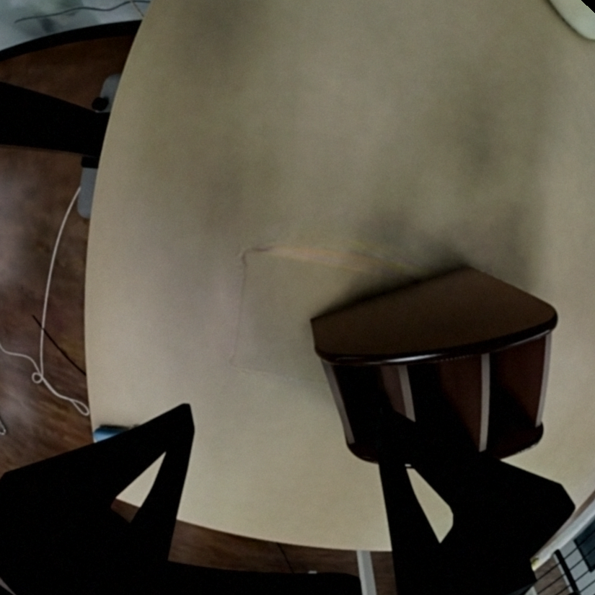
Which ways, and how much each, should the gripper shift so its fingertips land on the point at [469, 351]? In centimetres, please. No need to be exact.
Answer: 10cm right / 1cm up / 4cm forward
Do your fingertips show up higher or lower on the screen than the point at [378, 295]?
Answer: lower
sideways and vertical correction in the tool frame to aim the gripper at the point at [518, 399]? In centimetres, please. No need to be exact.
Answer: 19cm right / 5cm down
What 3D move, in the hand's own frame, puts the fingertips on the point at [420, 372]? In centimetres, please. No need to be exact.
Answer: 13cm right / 7cm down / 15cm forward
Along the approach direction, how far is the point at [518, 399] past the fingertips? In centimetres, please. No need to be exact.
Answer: 7cm
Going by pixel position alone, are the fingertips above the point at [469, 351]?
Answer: nope
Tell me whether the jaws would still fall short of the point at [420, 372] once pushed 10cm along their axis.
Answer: yep
